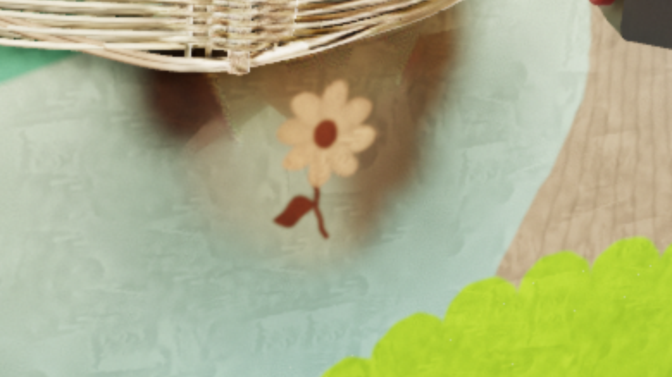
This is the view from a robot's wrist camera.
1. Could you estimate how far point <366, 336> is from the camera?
Roughly 550mm
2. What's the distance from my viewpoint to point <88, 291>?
Roughly 473mm
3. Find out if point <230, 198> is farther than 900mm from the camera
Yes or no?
No
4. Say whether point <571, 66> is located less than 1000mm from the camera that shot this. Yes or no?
Yes
